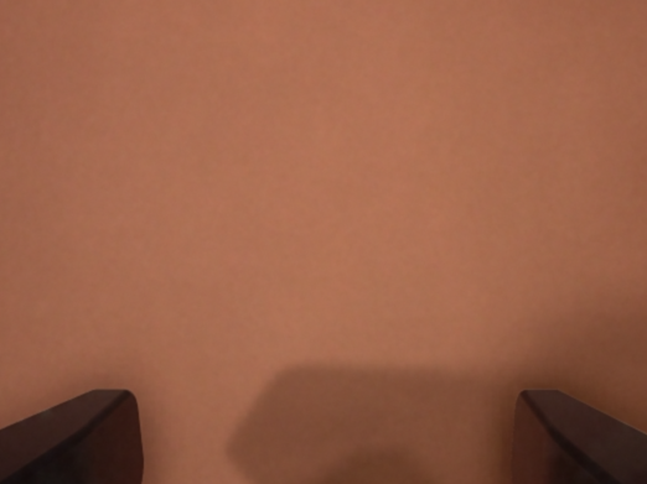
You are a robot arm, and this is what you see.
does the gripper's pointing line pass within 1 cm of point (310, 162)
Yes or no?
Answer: no
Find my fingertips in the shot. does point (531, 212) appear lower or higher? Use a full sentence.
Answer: Point (531, 212) is higher in the shot.
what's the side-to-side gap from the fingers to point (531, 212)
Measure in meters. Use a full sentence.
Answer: To line the gripper up with point (531, 212), it needs to move 0.025 m to the right.
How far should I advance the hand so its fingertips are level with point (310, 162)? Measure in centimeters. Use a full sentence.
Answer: Point (310, 162) lies ahead of the gripper tips, along the gripper axis, by 2.6 cm.
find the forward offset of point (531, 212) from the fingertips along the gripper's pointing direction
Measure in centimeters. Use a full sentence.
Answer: The fingertips would draw even with point (531, 212) after a forward move of 2.3 cm.
